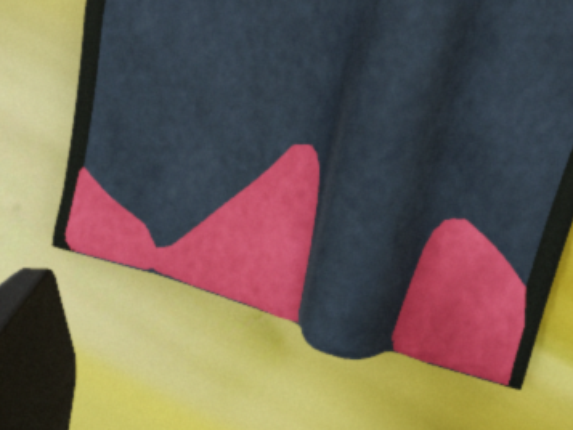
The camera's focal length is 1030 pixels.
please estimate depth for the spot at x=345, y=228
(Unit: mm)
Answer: 258
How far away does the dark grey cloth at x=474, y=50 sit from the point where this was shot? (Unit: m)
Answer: 0.258
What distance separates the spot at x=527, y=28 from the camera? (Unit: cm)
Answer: 25.6
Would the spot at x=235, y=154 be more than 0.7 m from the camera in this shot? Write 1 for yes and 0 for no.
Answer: 0
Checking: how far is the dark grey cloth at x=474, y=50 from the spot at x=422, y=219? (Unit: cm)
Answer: 4.6
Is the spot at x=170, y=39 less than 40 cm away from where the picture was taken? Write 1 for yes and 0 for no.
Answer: 1
